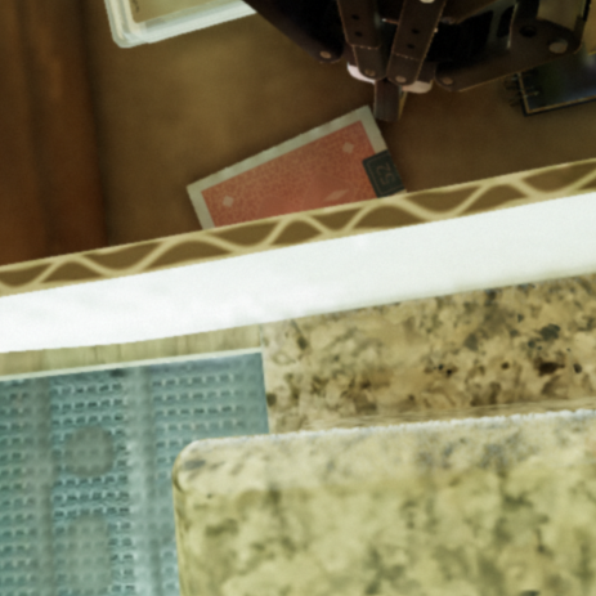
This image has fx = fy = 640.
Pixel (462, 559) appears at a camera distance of 183 mm.
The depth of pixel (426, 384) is 299 mm.
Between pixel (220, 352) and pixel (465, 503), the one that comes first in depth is pixel (465, 503).
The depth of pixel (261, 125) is 311 mm.
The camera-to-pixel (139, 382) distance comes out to 1211 mm.
